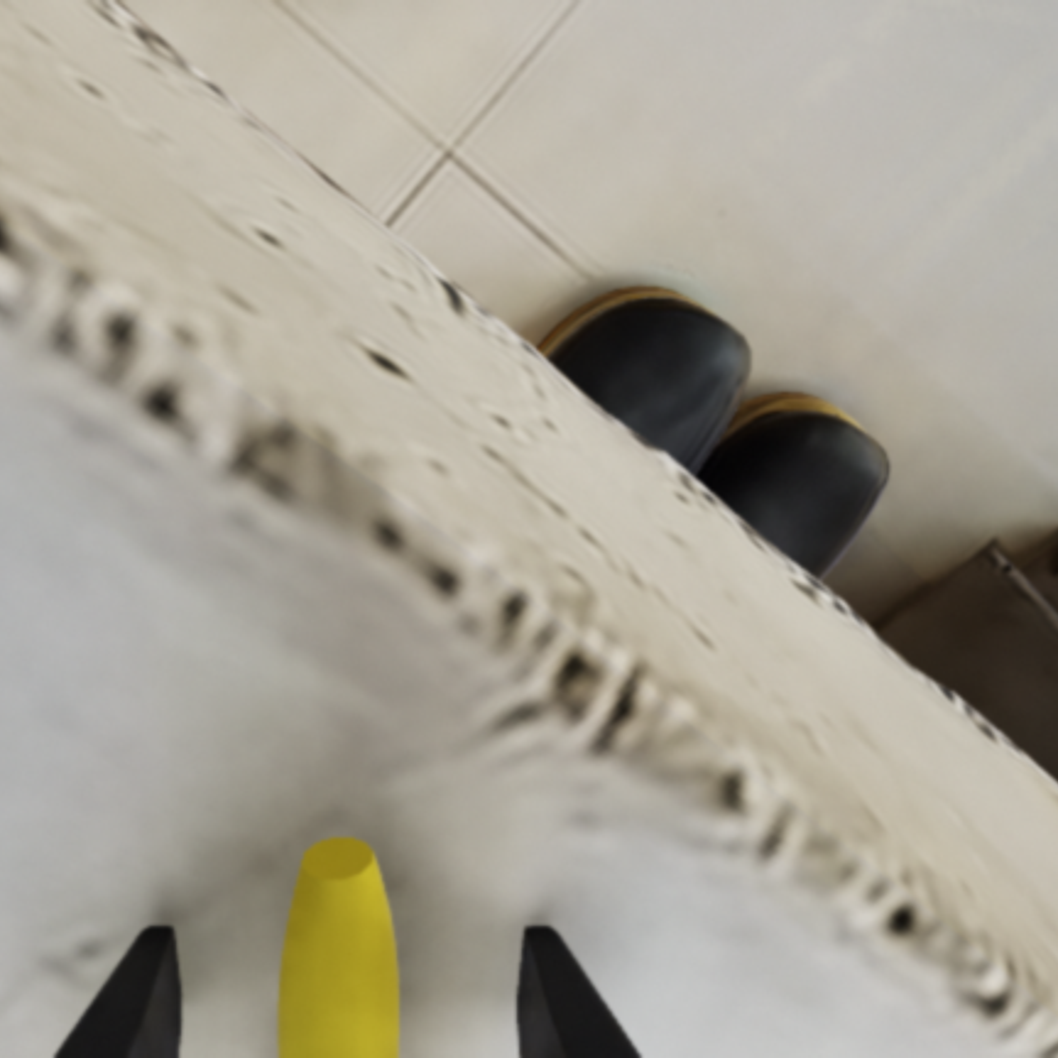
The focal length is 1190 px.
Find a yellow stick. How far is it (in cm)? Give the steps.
Location: (331, 941)
Edge pixels: (284, 947), (396, 947)
Span in pixels = 396 - 284 = 112 px
Physical span ~ 1.1 cm
Distance = focal length * physical span / span in pixels = 1190 * 1.1 / 112 = 11.7 cm
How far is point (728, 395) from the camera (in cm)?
63.0
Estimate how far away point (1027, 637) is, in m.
0.68
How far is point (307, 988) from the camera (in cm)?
11.2
